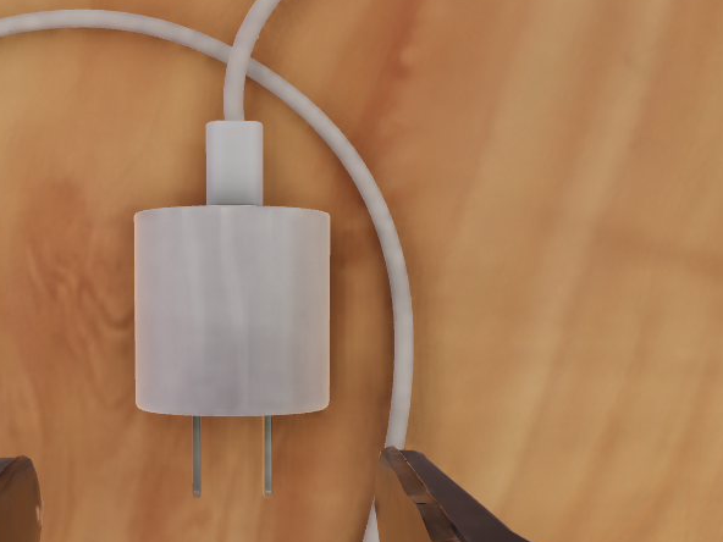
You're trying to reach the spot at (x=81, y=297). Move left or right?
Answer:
Left.
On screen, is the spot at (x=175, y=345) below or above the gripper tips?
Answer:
Above.
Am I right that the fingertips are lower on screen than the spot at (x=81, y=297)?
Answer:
Yes.
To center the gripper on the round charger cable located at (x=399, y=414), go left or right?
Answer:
Right.
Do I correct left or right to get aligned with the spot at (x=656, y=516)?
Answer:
Right.
